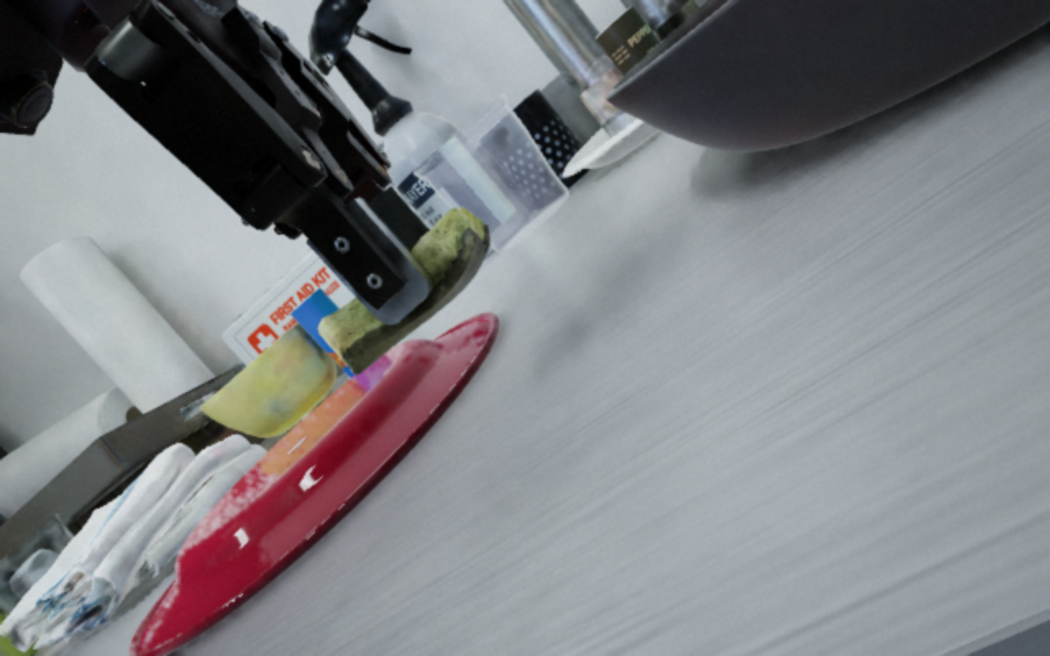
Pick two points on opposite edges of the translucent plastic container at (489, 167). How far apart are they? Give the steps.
Actual size ≈ 11.2 cm
Endpoints: (456, 130), (540, 224)
Size in pixels = √((540 − 456)² + (224 − 130)²) = 126 px
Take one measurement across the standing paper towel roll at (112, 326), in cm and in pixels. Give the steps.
Actual size ≈ 9.2 cm
Endpoints: (87, 350), (144, 298)
Size in pixels = √((144 − 87)² + (350 − 298)²) = 77 px
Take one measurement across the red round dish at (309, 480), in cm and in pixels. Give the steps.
Actual size ≈ 26.0 cm
Endpoints: (129, 651), (489, 311)
Size in pixels = √((489 − 129)² + (651 − 311)²) = 495 px
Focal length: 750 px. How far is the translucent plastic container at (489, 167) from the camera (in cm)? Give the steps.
Distance = focal length × actual size ÷ size in pixels = 750 × 11.2 ÷ 126 = 66.7 cm
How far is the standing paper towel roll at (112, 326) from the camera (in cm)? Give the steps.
Distance = focal length × actual size ÷ size in pixels = 750 × 9.2 ÷ 77 = 89.6 cm
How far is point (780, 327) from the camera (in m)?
0.166
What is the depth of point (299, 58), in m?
0.260
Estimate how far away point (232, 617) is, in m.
0.304
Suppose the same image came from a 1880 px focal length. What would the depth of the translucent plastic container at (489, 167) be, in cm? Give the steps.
Distance = focal length × actual size ÷ size in pixels = 1880 × 11.2 ÷ 126 = 167.1 cm
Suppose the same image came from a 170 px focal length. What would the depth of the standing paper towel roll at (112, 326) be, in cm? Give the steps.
Distance = focal length × actual size ÷ size in pixels = 170 × 9.2 ÷ 77 = 20.3 cm
